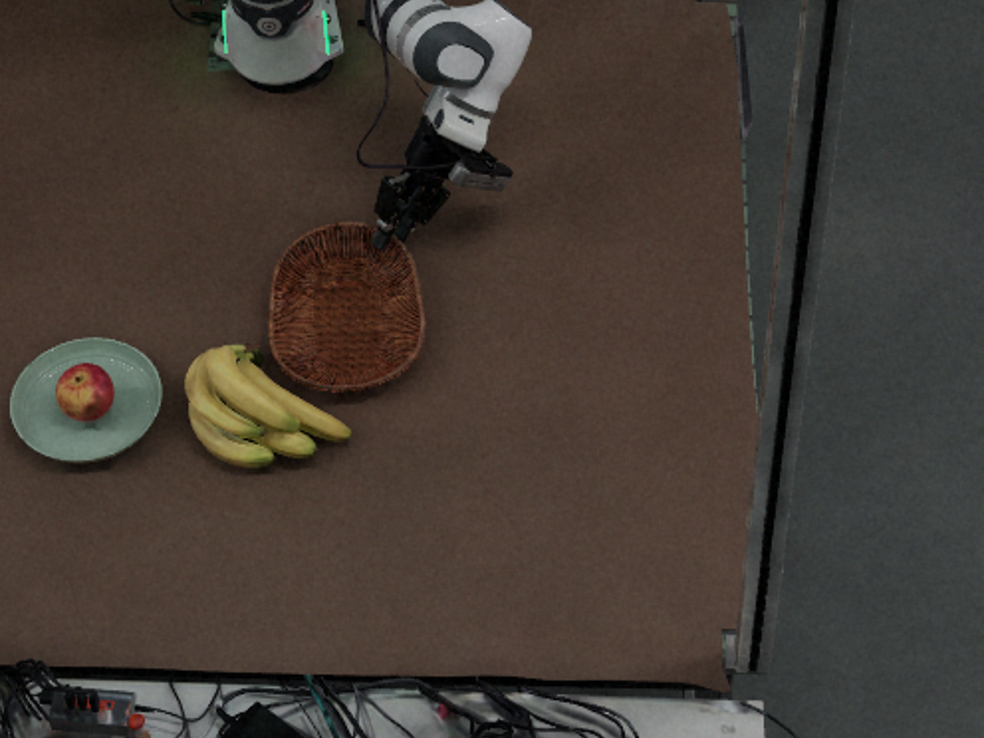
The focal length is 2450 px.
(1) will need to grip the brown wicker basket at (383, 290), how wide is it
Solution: around 0.21 m
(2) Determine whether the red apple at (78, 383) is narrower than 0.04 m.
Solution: no
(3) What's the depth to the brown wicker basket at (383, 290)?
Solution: around 3.30 m
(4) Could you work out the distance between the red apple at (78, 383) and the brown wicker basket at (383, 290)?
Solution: around 0.44 m
